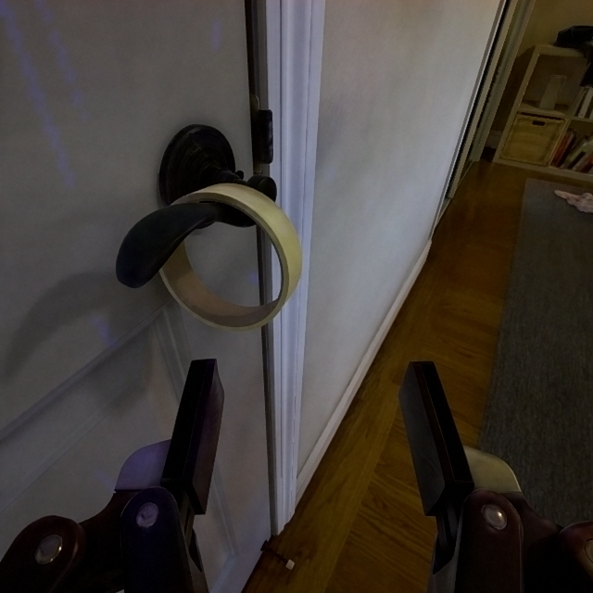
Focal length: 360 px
(1) Within 5cm, is the end effector aimed at point <280, 55>?
Solution: no
(2) my fingertips and point <319, 263>: how far apart? Give it in centimetres.
Solution: around 37.1cm
(3) how far is point <94, 88> off the gripper centerline, left or right? Give it in centimetres.
Solution: left by 9.5cm
